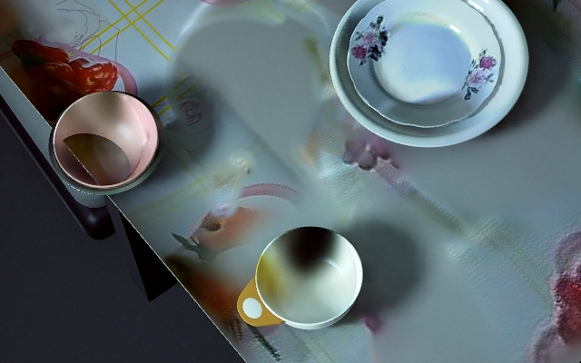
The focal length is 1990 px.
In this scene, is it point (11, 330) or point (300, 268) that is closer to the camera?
point (300, 268)

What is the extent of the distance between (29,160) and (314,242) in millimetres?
1084

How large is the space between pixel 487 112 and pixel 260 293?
1.038 ft

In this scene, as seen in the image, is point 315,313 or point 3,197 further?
point 3,197

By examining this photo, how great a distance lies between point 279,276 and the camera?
2043 millimetres

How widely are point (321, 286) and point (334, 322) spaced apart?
2.24 inches

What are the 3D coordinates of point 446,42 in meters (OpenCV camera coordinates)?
(0.168, -0.150, 2.147)

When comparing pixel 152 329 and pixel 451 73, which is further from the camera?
pixel 152 329

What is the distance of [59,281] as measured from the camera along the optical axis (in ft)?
9.65

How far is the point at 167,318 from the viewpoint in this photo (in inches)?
114.40

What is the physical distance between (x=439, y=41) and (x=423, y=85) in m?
0.06

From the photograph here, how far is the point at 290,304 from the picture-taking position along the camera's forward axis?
80.04 inches

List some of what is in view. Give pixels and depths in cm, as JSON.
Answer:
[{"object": "cream bowl", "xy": [311, 268], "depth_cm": 204.9}, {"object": "white dish", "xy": [508, 29], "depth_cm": 212.5}, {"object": "white plate", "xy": [450, 74], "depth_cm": 213.0}, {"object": "pink bowl", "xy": [135, 128], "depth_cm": 211.1}]

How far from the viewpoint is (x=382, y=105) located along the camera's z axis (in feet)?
6.90

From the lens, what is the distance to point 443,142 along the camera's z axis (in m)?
2.07

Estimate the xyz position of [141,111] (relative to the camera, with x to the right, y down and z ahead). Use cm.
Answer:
(-15.7, -7.4, 209.3)

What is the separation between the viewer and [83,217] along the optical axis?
9.385ft

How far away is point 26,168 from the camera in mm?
3028
